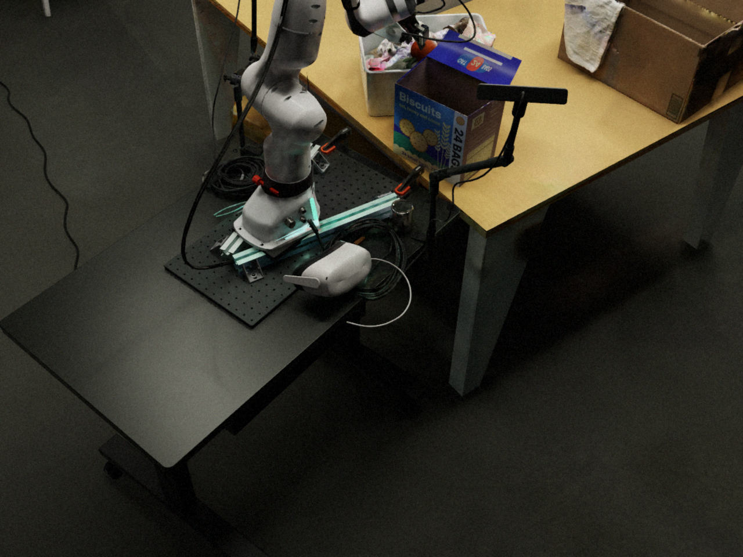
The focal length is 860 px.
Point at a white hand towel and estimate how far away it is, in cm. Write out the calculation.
Location: (586, 26)
Edges: (564, 19), (611, 39)
Size in the image = √((611 - 564)² + (39 - 19)²) = 51 px
Physical size ≈ 16.0 cm
Depth = focal length × physical size / size in the image = 860 × 16.0 / 51 = 269.8 cm
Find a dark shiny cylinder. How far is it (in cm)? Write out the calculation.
Location: (400, 222)
Edges: (401, 199), (401, 235)
Size in the image = 235 - 199 = 36 px
Physical size ≈ 9.2 cm
Depth = focal length × physical size / size in the image = 860 × 9.2 / 36 = 219.8 cm
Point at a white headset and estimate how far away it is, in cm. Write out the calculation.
Location: (325, 280)
Edges: (303, 291), (367, 250)
Size in the image = √((367 - 303)² + (291 - 250)²) = 76 px
Physical size ≈ 17.9 cm
Depth = focal length × physical size / size in the image = 860 × 17.9 / 76 = 202.6 cm
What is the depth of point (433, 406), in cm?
274.7
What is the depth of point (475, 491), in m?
2.543
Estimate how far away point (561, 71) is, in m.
2.718
